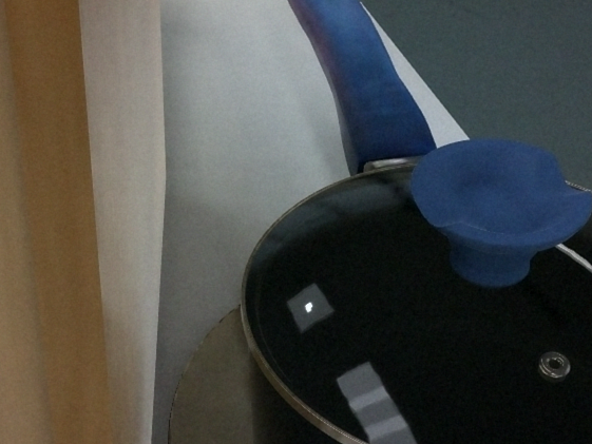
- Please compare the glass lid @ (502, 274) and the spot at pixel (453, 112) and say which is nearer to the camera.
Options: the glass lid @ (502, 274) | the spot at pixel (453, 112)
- the glass lid @ (502, 274)
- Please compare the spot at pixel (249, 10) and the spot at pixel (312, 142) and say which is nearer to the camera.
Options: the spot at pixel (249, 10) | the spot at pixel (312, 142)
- the spot at pixel (312, 142)
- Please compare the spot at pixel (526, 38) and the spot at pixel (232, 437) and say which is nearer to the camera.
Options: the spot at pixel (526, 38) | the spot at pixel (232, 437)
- the spot at pixel (232, 437)
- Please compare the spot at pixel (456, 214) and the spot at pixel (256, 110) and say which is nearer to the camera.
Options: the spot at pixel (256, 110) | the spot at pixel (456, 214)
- the spot at pixel (456, 214)
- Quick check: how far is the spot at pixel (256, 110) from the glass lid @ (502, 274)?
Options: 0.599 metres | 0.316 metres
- 0.316 metres
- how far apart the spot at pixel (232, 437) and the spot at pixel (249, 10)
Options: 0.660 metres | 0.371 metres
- 0.371 metres
